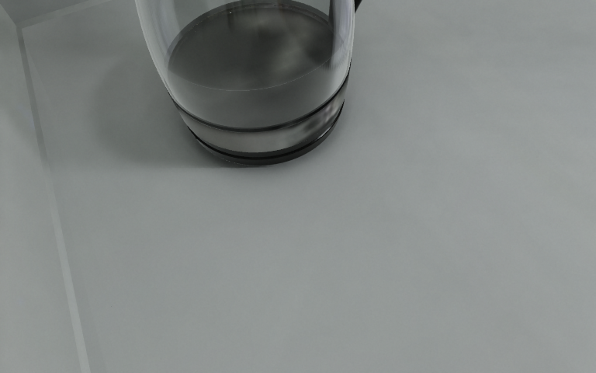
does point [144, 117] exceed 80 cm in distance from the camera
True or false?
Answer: False
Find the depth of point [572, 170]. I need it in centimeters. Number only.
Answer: 35.1
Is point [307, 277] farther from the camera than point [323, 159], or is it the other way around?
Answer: point [323, 159]
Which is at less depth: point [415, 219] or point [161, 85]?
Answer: point [415, 219]
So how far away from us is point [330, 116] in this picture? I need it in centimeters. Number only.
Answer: 34.9
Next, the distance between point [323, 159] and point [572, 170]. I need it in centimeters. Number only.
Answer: 20.3
